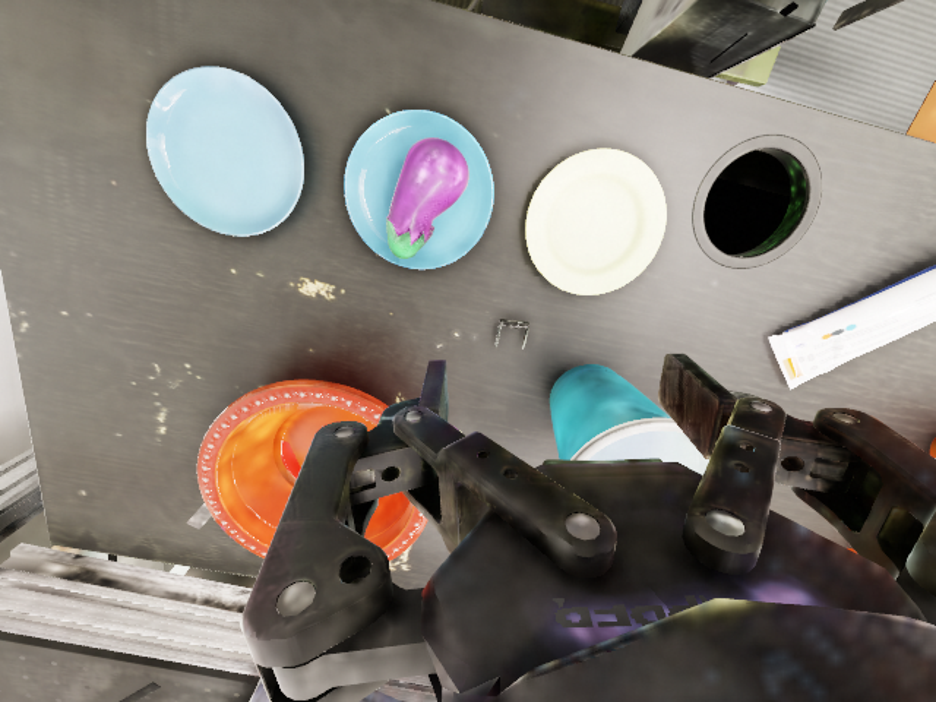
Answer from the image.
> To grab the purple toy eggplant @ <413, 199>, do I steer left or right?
left
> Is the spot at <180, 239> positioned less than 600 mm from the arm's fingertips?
yes
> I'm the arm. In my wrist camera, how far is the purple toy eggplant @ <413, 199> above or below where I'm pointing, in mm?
up 60 mm
